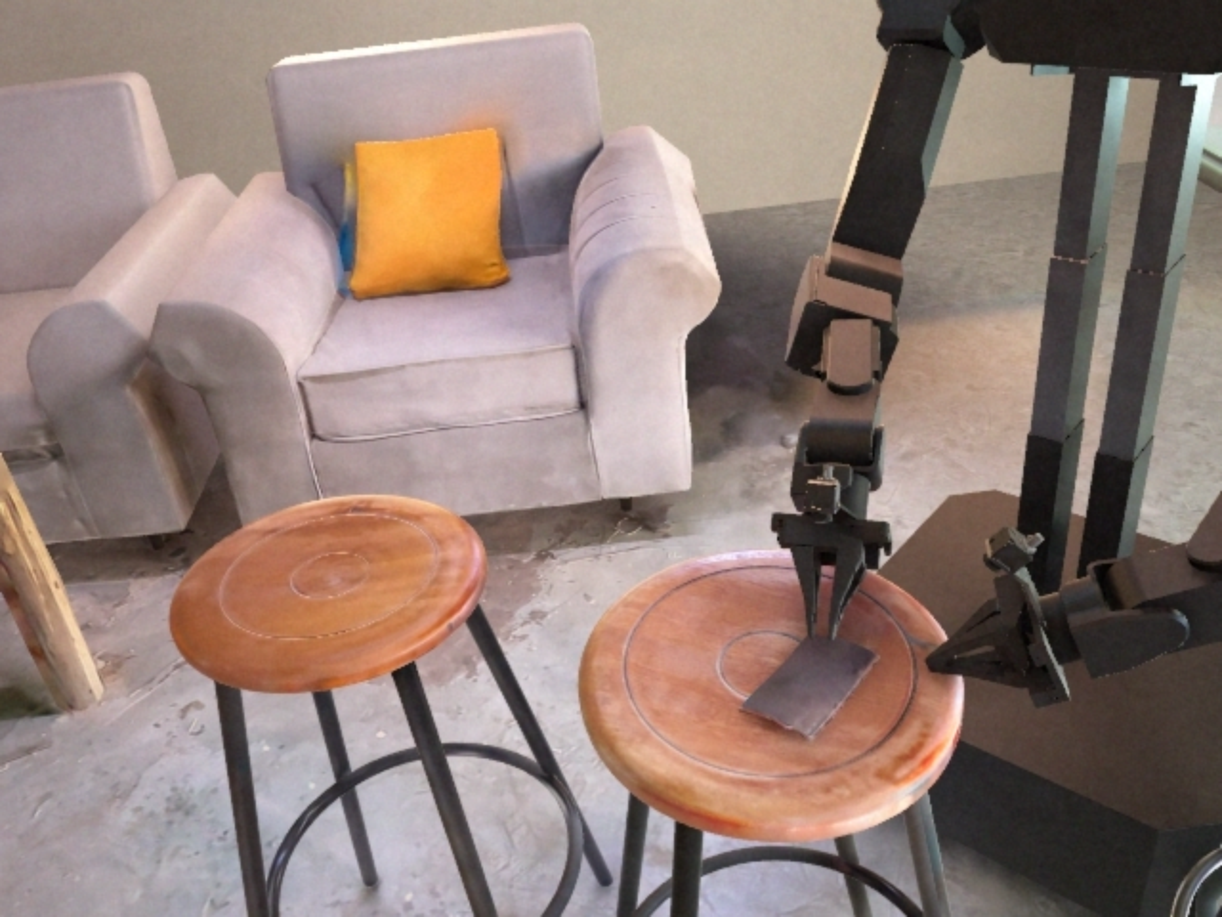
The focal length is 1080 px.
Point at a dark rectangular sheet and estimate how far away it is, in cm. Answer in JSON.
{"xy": [800, 692], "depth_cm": 91.6}
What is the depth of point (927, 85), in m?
1.20
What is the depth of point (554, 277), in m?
2.51
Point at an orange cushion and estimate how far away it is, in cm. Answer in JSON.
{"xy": [436, 235], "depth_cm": 246.2}
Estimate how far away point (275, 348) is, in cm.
213.7
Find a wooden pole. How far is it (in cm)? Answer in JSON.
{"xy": [27, 604], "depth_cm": 198.9}
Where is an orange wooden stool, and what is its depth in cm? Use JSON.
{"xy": [260, 591], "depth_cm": 110.5}
